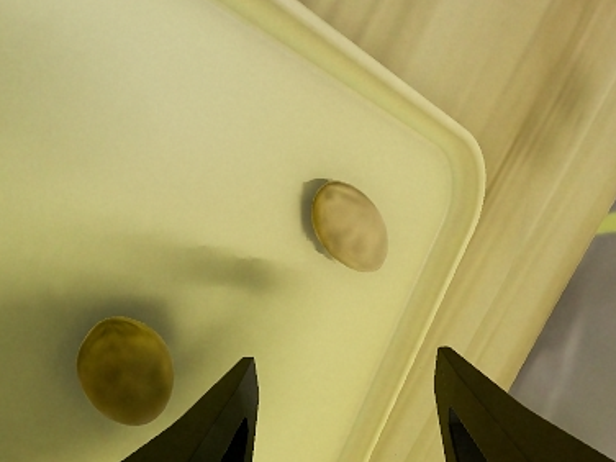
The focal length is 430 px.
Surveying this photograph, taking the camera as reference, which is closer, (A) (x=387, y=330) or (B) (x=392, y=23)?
(B) (x=392, y=23)

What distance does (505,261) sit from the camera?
0.816 ft

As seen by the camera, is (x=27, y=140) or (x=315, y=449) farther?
(x=315, y=449)

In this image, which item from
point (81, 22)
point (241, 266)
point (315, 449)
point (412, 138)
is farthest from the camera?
point (315, 449)

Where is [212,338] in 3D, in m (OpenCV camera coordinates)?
(-0.033, 0.037, 0.151)

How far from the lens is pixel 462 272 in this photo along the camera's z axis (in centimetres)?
22.8

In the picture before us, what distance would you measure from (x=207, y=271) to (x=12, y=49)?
0.241ft

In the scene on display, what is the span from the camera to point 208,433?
0.075 metres

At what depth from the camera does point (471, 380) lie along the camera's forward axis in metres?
0.084

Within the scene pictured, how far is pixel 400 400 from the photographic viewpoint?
0.235m

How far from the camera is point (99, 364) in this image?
11.3 centimetres

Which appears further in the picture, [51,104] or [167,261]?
[167,261]

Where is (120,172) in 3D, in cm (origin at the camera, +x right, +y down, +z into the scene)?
(-4.9, -1.5, 12.0)

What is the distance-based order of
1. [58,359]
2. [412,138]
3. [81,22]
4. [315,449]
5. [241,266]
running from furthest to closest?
[315,449]
[412,138]
[241,266]
[58,359]
[81,22]

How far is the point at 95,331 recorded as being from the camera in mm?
117

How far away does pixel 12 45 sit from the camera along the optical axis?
10.1cm

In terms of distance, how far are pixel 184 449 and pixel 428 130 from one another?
0.463 ft

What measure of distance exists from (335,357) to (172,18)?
14.0 cm

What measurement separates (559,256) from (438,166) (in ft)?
0.527

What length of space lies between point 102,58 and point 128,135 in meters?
0.018

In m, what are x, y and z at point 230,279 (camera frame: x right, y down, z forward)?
(-0.026, 0.017, 0.148)

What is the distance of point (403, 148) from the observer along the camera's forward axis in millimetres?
172

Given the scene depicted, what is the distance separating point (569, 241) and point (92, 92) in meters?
0.295
